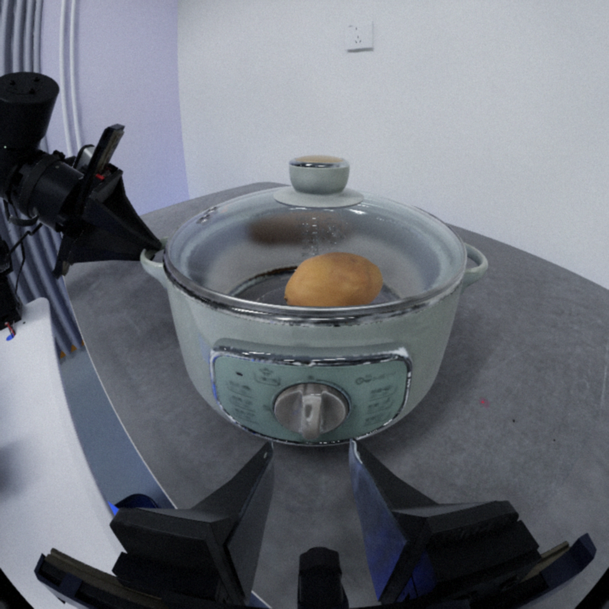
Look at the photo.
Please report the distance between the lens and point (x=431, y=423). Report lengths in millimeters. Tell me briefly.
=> The range from the camera to point (x=431, y=423) is 230 millimeters.
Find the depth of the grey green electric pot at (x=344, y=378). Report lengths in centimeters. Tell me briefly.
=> In camera coordinates, the grey green electric pot at (x=344, y=378) has a depth of 14.2 centimeters.
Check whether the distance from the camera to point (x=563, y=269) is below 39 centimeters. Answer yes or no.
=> No
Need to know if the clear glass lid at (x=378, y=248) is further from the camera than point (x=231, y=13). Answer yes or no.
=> No
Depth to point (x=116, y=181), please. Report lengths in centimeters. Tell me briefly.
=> The depth of point (x=116, y=181) is 21.7 centimeters.
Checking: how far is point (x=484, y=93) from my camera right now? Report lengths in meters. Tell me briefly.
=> The distance between the lens and point (x=484, y=93) is 0.459 meters.
